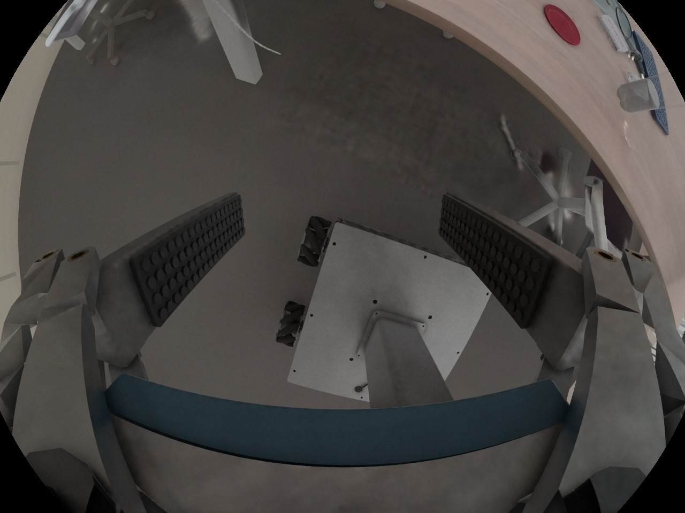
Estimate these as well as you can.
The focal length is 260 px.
The offset in depth of the point at 377,276 relative to the point at 324,456 is 72.4 centimeters.
The scene depth at the point at 449,272 is 73.4 centimeters.
The range from the camera to the point at 609,233 is 56.8 centimeters.
Ranking the point at 480,308 and the point at 550,305 by depth, the farther comes out as the point at 480,308.
The distance between the lens and the point at 125,365 is 4.1 centimeters.
The 3D distance between the point at 377,276 and the point at 125,365 comes to 71.4 centimeters.
